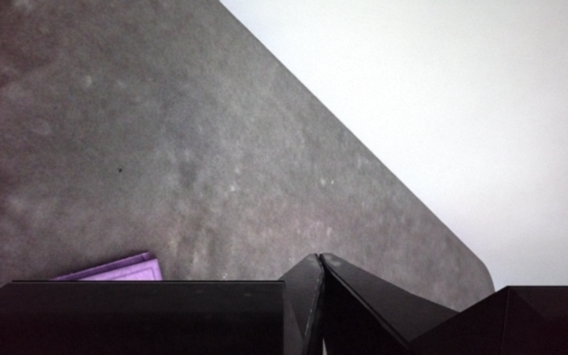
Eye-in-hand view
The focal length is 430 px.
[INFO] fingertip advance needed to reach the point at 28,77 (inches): 10
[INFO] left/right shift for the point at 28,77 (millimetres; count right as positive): -220
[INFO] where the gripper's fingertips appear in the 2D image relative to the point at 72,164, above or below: below
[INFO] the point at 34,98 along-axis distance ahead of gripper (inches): 10
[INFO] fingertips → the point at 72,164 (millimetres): 317
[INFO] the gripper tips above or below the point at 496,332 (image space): above
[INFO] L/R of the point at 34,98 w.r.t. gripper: left
